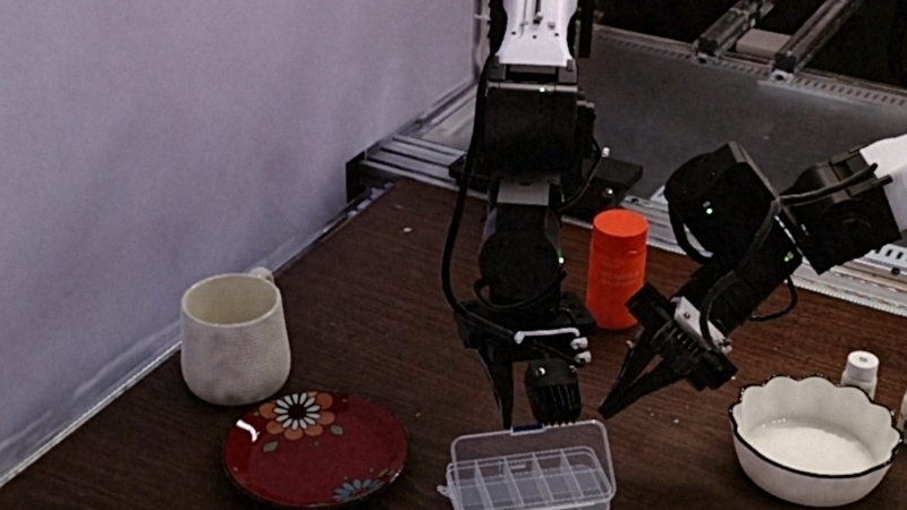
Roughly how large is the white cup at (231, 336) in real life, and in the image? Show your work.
Actual size ≈ 12.4 cm
Edges: (221, 275), (243, 404)
Size in pixels = sqrt((243 - 221)^2 + (404 - 275)^2) = 131 px
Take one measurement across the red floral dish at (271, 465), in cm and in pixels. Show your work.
Actual size ≈ 15.9 cm
Edges: (222, 451), (410, 451)
Size in pixels = 410 - 222 = 188 px
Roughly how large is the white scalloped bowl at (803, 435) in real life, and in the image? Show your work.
Actual size ≈ 13.3 cm
Edges: (729, 416), (890, 463)
Size in pixels = sqrt((890 - 729)^2 + (463 - 416)^2) = 168 px
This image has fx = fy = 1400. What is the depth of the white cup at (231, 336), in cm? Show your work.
Distance from the camera = focal length * actual size / size in pixels = 1400 * 12.4 / 131 = 132.5 cm
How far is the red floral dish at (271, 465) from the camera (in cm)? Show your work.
Distance from the camera = focal length * actual size / size in pixels = 1400 * 15.9 / 188 = 118.4 cm
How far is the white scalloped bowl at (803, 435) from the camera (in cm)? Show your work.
Distance from the camera = focal length * actual size / size in pixels = 1400 * 13.3 / 168 = 110.8 cm
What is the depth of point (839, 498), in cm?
113.0
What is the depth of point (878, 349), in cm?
133.5
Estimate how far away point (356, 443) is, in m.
1.208
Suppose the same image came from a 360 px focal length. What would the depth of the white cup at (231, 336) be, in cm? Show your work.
Distance from the camera = focal length * actual size / size in pixels = 360 * 12.4 / 131 = 34.1 cm
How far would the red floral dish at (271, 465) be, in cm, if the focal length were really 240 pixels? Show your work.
Distance from the camera = focal length * actual size / size in pixels = 240 * 15.9 / 188 = 20.3 cm
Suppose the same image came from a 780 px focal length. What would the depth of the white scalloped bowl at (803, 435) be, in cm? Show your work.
Distance from the camera = focal length * actual size / size in pixels = 780 * 13.3 / 168 = 61.8 cm
